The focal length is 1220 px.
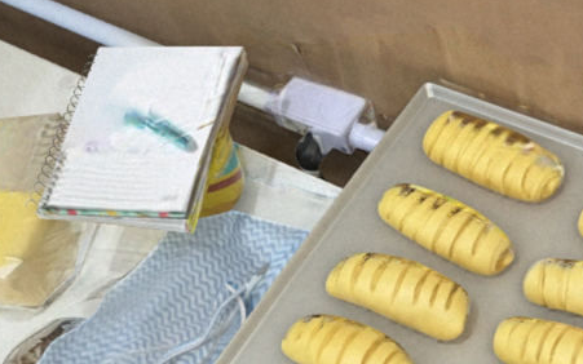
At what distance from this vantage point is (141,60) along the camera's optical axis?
1.249 meters

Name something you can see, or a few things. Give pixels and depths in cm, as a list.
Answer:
- pastry [431, 307]: 100.9 cm
- spiral notebook [138, 136]: 118.5 cm

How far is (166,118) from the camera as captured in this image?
1190 millimetres

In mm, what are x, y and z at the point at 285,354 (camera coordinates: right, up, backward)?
(-6, -147, -1041)

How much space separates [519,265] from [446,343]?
0.316 ft

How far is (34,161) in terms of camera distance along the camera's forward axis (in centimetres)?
129.7

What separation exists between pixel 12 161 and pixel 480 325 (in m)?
0.551

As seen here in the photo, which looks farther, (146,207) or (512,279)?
(146,207)

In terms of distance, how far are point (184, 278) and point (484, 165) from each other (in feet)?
0.972

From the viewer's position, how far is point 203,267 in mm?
1148

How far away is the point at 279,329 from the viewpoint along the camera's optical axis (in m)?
1.069

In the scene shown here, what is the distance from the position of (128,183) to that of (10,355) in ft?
0.673

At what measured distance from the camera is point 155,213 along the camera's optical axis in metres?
1.123

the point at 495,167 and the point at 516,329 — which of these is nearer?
the point at 516,329

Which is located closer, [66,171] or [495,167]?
[495,167]

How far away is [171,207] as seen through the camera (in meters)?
1.117

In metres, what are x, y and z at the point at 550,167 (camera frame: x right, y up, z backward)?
(0.227, 0.013, -1.072)

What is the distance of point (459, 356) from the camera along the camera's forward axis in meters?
1.015
